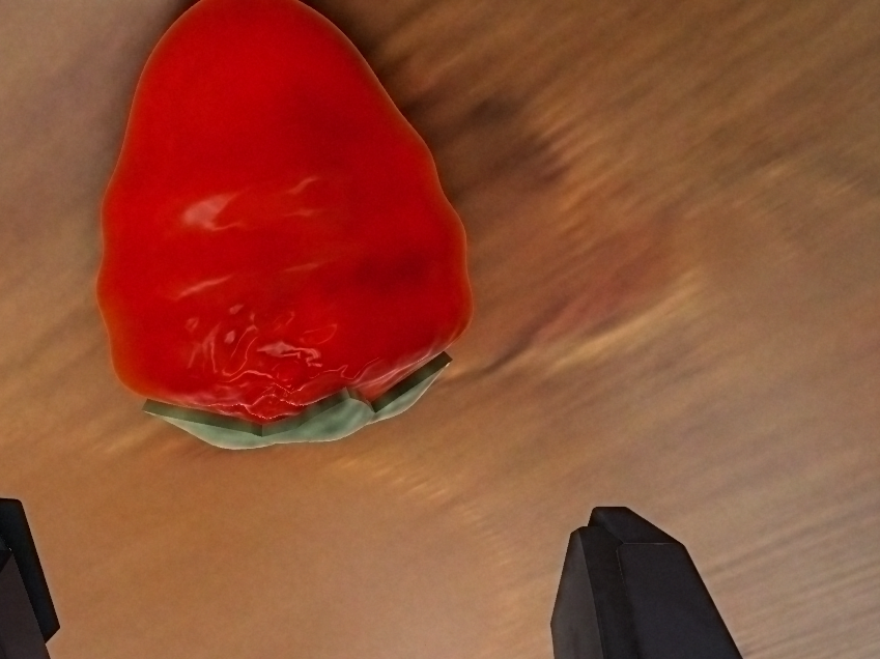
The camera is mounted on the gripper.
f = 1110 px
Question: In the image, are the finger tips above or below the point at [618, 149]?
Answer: Below

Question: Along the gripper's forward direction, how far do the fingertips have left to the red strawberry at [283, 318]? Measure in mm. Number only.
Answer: 9

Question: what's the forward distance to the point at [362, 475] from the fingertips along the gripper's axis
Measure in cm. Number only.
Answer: 4.9

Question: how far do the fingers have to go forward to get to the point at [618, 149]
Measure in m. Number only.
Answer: 0.049

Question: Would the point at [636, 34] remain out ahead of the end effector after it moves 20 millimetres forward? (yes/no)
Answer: Yes

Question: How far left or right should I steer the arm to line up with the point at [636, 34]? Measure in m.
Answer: right by 0.038

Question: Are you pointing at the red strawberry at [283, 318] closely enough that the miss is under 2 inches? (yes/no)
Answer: Yes

